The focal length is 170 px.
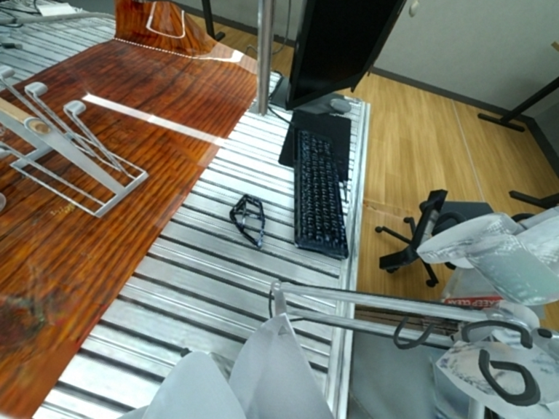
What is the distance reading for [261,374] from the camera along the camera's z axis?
14.8 cm

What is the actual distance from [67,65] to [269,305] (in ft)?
3.115

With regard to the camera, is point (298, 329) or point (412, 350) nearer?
point (298, 329)

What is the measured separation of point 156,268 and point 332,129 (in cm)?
63.0

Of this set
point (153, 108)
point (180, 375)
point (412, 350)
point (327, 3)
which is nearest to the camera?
point (180, 375)

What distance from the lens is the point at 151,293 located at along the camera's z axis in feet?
1.054

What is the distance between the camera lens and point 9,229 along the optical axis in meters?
0.332

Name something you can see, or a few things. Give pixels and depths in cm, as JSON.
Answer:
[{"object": "black keyboard", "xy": [316, 178], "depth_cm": 46.8}, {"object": "monitor", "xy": [330, 25], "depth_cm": 41.8}, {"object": "white cup rack", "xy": [41, 134], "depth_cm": 23.9}]

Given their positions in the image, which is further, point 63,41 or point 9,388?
point 63,41

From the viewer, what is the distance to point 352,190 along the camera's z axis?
492mm

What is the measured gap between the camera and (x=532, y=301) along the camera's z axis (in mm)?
113

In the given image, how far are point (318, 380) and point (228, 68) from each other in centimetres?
95.8

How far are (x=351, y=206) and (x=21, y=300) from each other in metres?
0.664

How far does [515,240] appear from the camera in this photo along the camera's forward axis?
120 mm

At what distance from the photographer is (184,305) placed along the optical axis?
32.0 centimetres

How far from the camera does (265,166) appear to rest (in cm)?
48.8

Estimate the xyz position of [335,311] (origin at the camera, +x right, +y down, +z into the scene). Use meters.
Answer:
(0.111, 0.205, 0.350)

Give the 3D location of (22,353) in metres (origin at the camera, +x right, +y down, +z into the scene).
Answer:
(-0.386, 0.217, 0.262)
